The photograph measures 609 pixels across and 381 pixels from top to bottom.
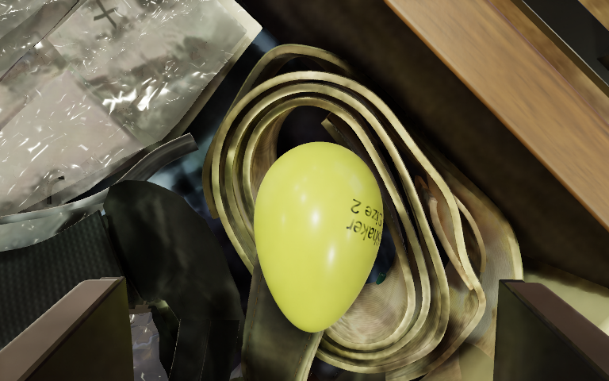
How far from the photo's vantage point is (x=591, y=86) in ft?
3.45

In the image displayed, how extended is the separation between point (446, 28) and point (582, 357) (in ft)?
0.24

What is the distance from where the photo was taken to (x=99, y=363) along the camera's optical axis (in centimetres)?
6.8

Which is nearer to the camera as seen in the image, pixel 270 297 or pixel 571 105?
pixel 571 105

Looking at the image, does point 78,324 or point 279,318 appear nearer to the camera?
point 78,324

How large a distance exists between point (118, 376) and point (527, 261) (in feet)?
0.54

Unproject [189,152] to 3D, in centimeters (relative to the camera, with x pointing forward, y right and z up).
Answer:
(17.5, -4.1, 1.4)

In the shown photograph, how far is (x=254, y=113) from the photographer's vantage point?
0.15 metres

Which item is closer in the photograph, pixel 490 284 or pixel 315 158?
pixel 315 158

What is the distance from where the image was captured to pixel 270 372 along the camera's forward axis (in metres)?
0.14

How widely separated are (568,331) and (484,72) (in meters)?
0.06

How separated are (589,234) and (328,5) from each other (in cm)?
9.2

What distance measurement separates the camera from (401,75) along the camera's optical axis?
139 millimetres

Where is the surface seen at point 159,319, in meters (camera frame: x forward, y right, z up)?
(0.145, -0.043, -0.038)

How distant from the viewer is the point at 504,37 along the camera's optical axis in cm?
10.7

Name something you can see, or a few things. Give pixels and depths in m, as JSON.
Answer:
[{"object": "brown coiled belt", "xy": [454, 307], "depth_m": 0.184}]

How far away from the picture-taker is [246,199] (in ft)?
0.53

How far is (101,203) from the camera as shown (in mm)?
169
